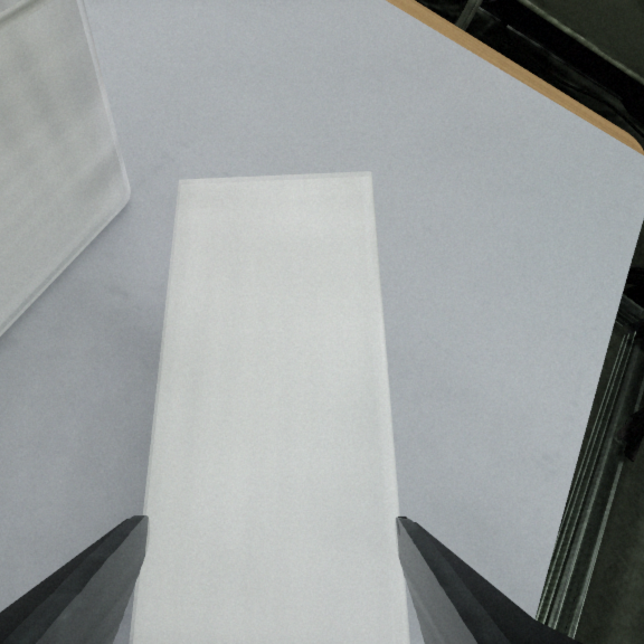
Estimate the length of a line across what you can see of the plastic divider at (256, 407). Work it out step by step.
Physical size ~ 5.3 cm
Edge pixels: (154, 407), (391, 407)
Size in the image = 391 - 154 = 237 px
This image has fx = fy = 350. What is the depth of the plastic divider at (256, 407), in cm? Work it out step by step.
Depth = focal length * physical size / size in the image = 350 * 5.3 / 237 = 7.8 cm
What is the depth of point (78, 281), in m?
0.159
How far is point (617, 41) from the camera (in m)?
1.024
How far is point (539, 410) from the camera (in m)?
0.175
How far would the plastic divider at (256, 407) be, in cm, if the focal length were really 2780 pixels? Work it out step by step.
Depth = focal length * physical size / size in the image = 2780 * 5.3 / 237 = 62.2 cm
